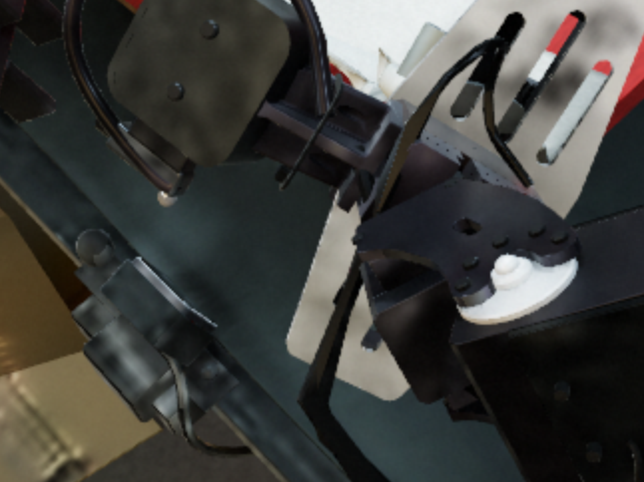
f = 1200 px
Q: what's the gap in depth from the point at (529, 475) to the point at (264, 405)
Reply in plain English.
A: Something like 325 mm.
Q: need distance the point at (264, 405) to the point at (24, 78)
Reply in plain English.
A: My estimate is 195 mm.
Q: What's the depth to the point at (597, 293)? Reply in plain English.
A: 239 mm from the camera.
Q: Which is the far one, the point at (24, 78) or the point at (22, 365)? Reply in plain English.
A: Farther: the point at (22, 365)
